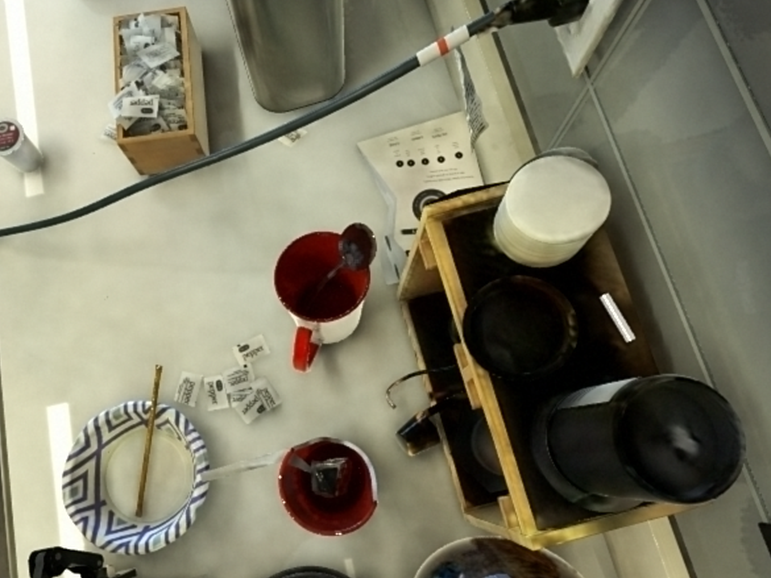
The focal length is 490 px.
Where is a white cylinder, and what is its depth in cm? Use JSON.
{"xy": [542, 221], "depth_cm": 32.3}
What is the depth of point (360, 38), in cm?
63.7
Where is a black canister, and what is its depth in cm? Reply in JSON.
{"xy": [605, 441], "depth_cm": 26.0}
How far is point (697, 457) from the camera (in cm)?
26.2
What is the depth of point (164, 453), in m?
0.535
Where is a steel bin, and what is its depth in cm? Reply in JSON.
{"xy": [302, 62], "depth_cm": 55.1}
